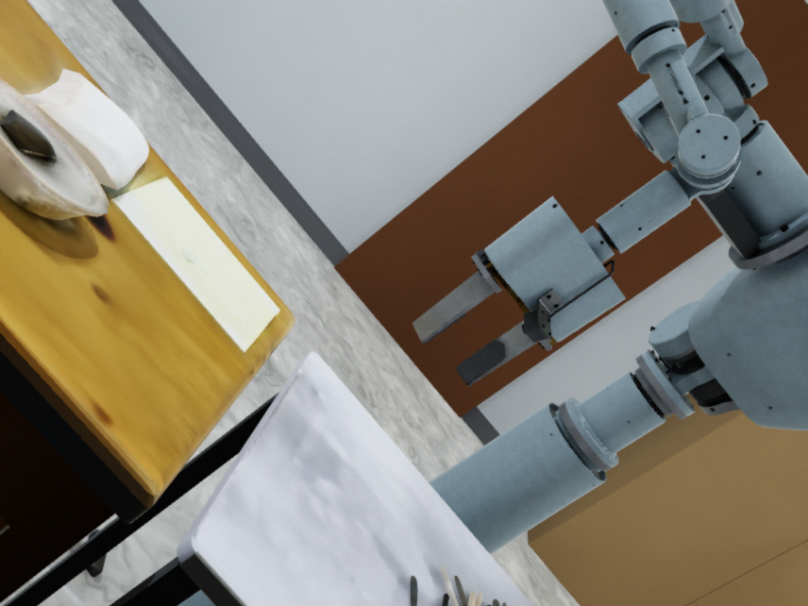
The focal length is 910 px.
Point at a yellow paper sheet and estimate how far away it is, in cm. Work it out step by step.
Position in the image: (184, 236)
Edge pixels: (138, 187), (262, 332)
Size in pixels = sqrt((262 - 138)^2 + (332 - 187)^2) = 191 px
Real size ≈ 21.3 cm
Depth = focal length * real size / size in pixels = 910 * 21.3 / 191 = 101.5 cm
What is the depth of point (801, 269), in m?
1.147
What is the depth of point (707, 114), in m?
0.810
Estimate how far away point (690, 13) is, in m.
1.046
